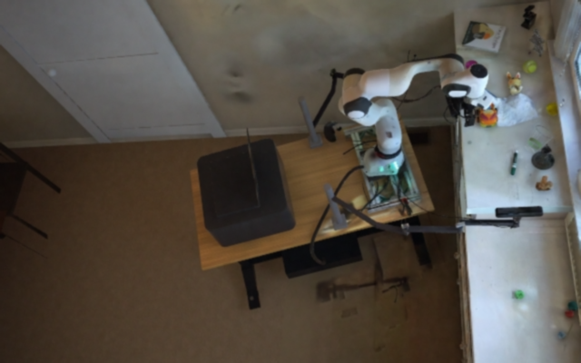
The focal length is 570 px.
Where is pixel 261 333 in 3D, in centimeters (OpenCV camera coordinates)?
(-18.0, 95.9, 360.0)

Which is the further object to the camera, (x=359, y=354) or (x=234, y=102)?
(x=234, y=102)

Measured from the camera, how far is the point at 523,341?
2.446 meters

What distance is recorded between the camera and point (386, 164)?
9.347 ft

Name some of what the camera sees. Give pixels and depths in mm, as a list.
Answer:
- clear cup (539,132): 2556 mm
- black clamp (530,20): 2842 mm
- white mottled sheet (516,113): 2694 mm
- yellow animal toy (515,83): 2734 mm
- book (475,30): 2956 mm
- dark metal candle holder (541,160): 2550 mm

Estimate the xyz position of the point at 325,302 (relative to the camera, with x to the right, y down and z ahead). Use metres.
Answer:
(0.221, 0.765, 3.600)

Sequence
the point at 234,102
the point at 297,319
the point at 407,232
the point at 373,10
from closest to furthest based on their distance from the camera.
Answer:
the point at 407,232 < the point at 373,10 < the point at 297,319 < the point at 234,102

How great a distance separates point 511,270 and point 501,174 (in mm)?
439

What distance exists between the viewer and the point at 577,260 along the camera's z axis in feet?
8.039

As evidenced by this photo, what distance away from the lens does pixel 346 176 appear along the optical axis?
293.3 cm

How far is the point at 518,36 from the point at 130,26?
7.026 feet

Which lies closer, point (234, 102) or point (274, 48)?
point (274, 48)

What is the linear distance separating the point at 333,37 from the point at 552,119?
1.297m

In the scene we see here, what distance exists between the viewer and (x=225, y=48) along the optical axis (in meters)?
3.485

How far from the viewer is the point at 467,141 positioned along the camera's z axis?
269.7 cm

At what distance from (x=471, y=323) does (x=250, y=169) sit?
4.153 feet

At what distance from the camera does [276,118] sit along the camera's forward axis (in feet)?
13.476

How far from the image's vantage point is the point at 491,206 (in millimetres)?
2528
